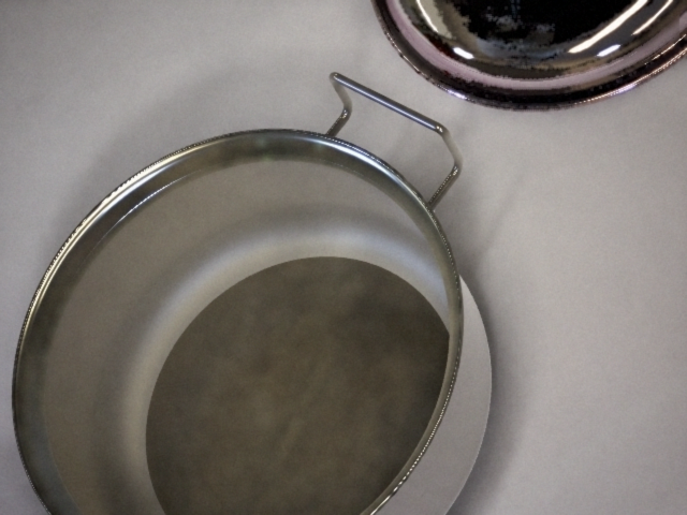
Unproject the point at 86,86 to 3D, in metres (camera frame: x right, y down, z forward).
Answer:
(-0.061, -0.041, 0.617)

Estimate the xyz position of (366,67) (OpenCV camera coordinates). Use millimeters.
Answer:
(5, -43, 590)

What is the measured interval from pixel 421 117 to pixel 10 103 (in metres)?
0.136

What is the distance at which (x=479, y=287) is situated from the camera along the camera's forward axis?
0.557 metres

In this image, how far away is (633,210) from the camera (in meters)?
0.550

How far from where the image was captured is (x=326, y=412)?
557mm

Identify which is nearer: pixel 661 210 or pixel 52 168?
pixel 661 210

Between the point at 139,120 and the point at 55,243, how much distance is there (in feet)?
0.114

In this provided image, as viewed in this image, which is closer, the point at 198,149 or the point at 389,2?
the point at 198,149

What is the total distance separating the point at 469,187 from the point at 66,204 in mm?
100

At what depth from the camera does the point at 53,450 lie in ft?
1.779

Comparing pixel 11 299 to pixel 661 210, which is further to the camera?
pixel 11 299

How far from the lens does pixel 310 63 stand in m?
0.596

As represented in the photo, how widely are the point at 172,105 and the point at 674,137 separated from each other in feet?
0.402

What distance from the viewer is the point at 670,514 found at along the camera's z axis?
52.0 cm

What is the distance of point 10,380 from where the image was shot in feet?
1.941

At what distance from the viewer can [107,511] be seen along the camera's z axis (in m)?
0.556
